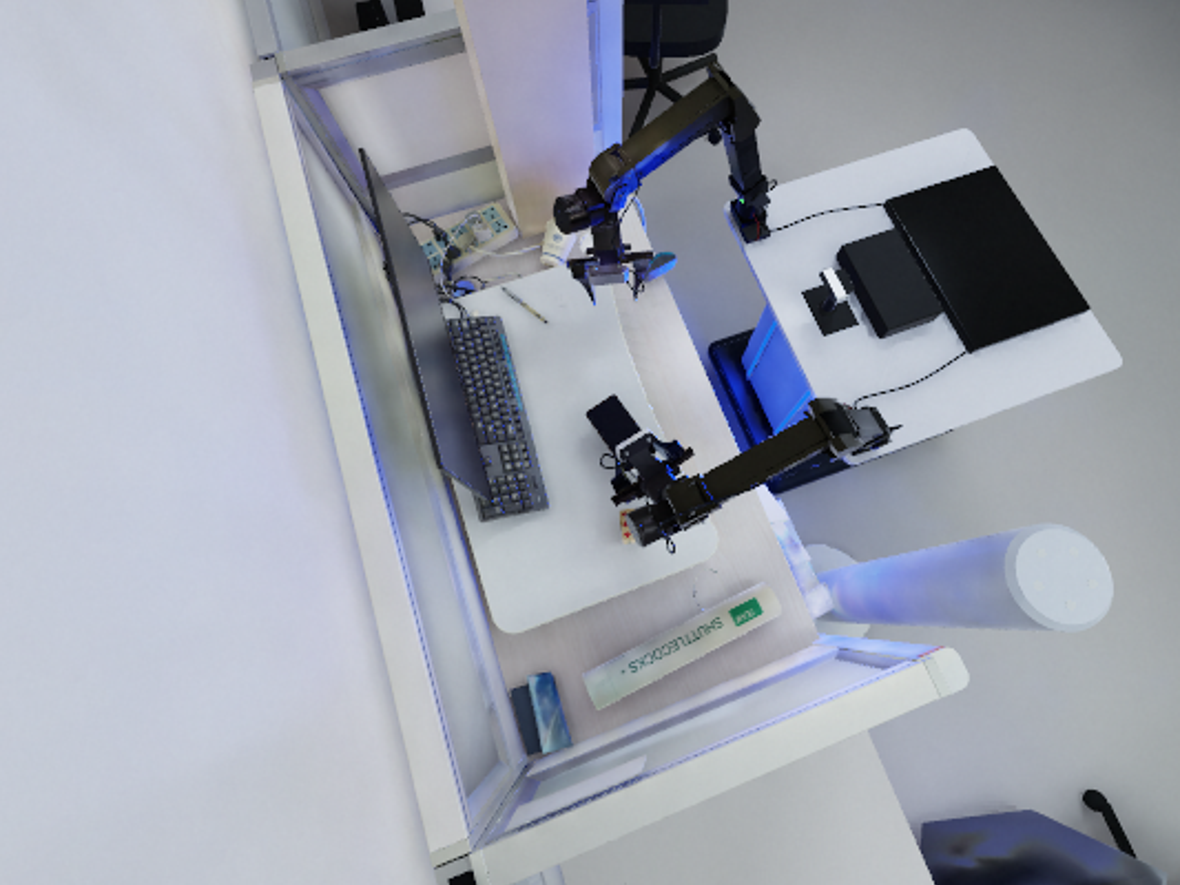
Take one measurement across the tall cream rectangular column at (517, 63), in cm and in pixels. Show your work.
Physical size ≈ 20.1 cm
Opposite edges: (474, 75), (588, 45)
Apparent size = √((588 − 474)² + (75 − 45)²) = 118 px
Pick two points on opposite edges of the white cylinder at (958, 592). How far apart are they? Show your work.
Physical size ≈ 15.4 cm
Opposite edges: (957, 542), (960, 627)
Apparent size = √((960 − 957)² + (627 − 542)²) = 85 px
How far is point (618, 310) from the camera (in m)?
1.35
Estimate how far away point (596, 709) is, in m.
1.06
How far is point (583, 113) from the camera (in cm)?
113.4
